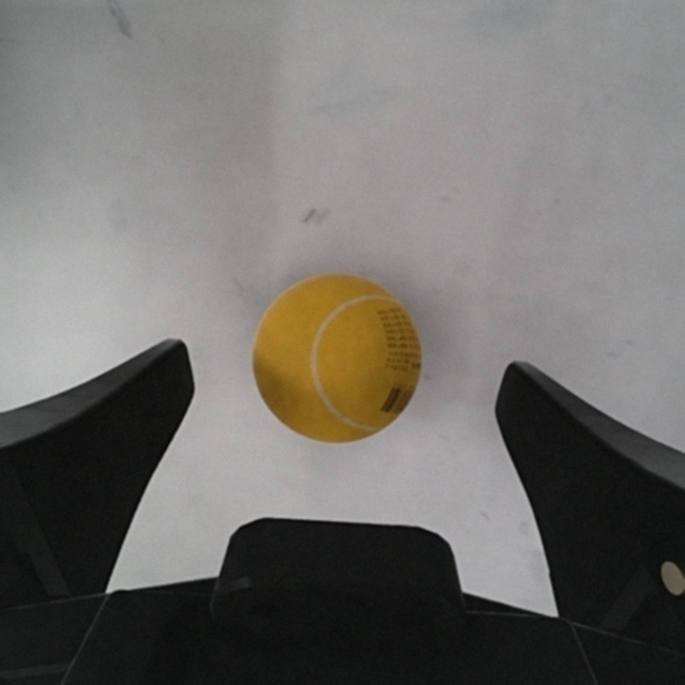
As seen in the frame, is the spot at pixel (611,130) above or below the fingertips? above
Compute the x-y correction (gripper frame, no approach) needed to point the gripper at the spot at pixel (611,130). right by 10.2 centimeters and up by 6.8 centimeters
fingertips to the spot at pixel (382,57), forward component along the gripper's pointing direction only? 8.1 centimeters
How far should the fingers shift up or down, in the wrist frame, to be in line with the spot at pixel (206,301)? up by 0.5 centimeters
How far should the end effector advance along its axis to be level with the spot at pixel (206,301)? 4.6 centimeters
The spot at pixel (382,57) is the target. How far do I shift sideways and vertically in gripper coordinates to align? right by 1.2 centimeters and up by 9.2 centimeters
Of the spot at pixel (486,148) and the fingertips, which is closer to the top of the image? the spot at pixel (486,148)
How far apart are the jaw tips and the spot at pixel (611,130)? 14.4 centimeters
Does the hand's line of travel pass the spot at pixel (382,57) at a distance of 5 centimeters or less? no
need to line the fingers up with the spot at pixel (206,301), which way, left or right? left
